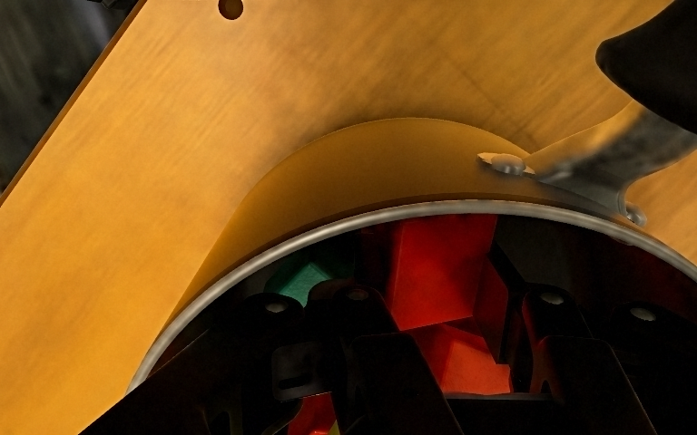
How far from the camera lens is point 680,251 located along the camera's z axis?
21.7 cm

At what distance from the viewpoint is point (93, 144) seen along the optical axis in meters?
0.198

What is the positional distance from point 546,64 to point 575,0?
0.074ft

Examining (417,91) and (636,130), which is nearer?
(636,130)

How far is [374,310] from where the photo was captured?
113 millimetres

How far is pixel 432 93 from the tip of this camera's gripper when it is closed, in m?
0.065

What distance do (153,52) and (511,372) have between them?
157 millimetres

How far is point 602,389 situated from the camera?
8.5 cm

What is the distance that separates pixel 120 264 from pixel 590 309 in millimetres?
194

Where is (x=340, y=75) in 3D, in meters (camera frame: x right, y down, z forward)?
(-0.003, -0.052, 0.190)

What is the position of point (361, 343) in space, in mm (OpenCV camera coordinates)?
(2, 23, 94)

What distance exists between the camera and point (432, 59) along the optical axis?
7.40 inches

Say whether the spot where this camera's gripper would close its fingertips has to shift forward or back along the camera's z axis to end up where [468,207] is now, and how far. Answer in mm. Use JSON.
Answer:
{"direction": "back", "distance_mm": 68}

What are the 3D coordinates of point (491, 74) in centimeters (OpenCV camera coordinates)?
(5.2, -5.2, 19.0)

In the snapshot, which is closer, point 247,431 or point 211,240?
point 247,431

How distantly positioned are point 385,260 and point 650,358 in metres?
0.067

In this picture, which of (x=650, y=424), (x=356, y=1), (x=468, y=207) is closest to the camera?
(x=650, y=424)

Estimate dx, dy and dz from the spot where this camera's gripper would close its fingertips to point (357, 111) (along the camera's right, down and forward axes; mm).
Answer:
(-20, -54, 28)

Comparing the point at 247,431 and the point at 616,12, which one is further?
the point at 616,12

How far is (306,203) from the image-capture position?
0.120 meters

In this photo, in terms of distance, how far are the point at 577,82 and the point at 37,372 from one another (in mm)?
257

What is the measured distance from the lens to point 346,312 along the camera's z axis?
11.2 centimetres

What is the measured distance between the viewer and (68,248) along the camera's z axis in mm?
214

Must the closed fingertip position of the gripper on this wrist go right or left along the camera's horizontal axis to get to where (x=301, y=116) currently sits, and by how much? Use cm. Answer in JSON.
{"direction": "left", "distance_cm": 4.1}

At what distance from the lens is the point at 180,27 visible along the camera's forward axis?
18.3cm

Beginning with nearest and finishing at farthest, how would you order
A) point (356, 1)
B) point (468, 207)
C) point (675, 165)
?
point (468, 207) < point (356, 1) < point (675, 165)
